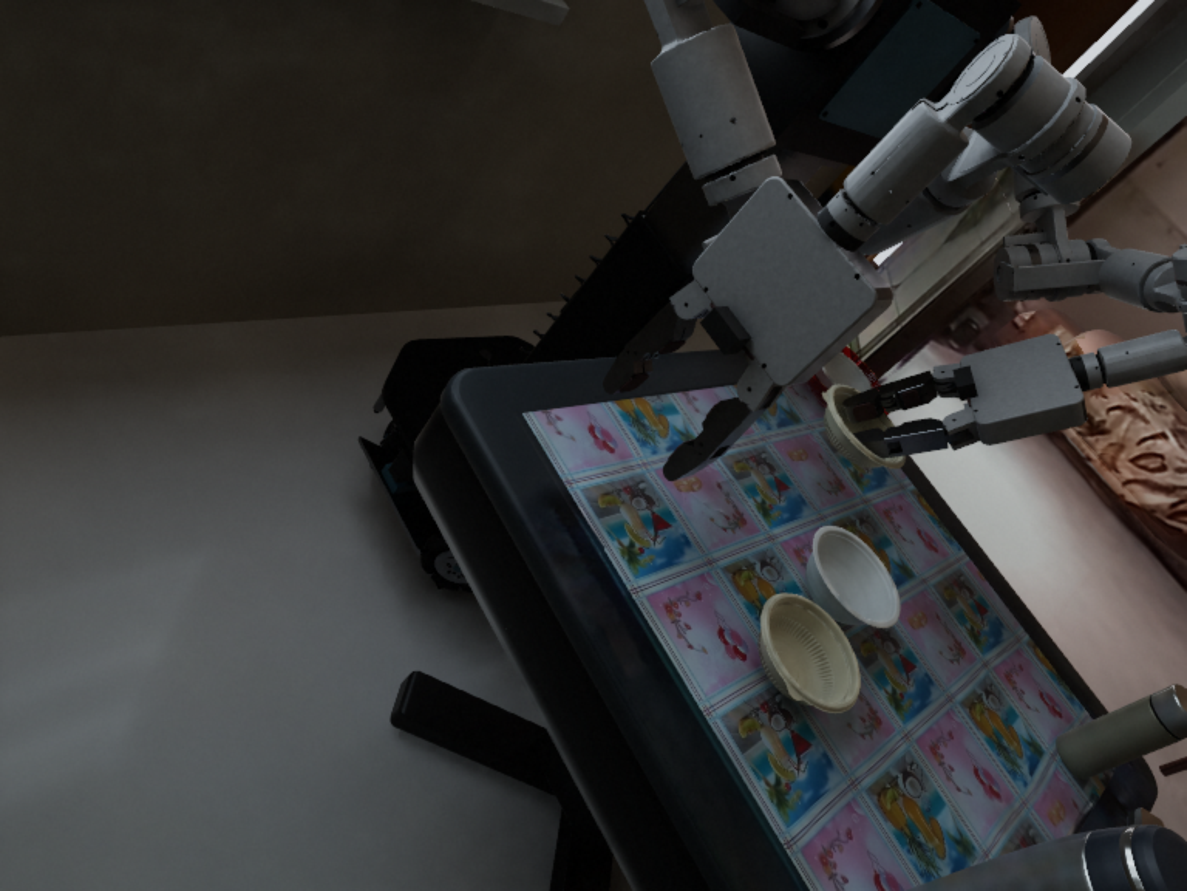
Query: Let me know the length of the small beige thermos bottle at pixel (x=1115, y=730). I need it in centimetres. A rough figure will do.
Result: Roughly 15 centimetres.
Query: how wide would u say the cream bowl at pixel (x=821, y=662) is
I need it in centimetres. A rough figure will do.
Result: Roughly 15 centimetres.
Query: What's the distance between the white bowl at pixel (x=858, y=585) and the cream bowl at pixel (x=821, y=662), in centimetres? A rough figure will do.
Result: Roughly 18 centimetres.
Query: Please tell me the depth of the cream bowl at pixel (x=821, y=662) as seen from the camera. I need it in centimetres. A rough figure will do.
Result: Roughly 106 centimetres.
